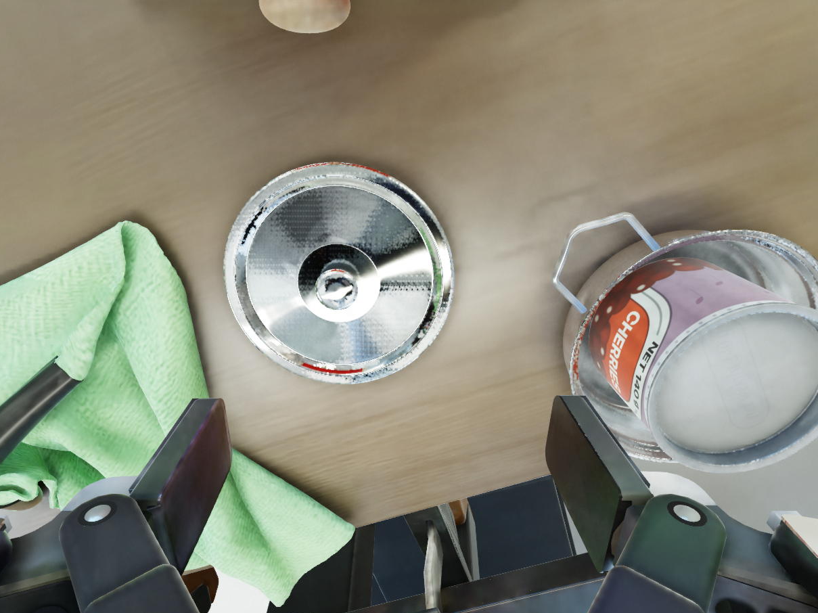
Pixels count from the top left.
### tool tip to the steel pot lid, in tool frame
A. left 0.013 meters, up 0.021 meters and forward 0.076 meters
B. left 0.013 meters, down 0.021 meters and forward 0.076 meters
A. left 0.013 meters, up 0.021 meters and forward 0.076 meters

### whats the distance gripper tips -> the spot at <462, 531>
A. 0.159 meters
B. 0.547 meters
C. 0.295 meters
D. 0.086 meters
C. 0.295 meters

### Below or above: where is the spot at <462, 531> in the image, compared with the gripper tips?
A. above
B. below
B. below

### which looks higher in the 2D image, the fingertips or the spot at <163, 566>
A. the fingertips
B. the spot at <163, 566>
A. the fingertips

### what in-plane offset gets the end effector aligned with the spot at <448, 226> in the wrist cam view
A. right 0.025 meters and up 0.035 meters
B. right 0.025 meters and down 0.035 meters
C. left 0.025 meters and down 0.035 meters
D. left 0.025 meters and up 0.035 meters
A. right 0.025 meters and up 0.035 meters

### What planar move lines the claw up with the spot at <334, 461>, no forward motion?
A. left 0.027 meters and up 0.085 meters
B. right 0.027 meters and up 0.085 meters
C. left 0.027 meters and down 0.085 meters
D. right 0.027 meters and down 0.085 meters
C. left 0.027 meters and down 0.085 meters

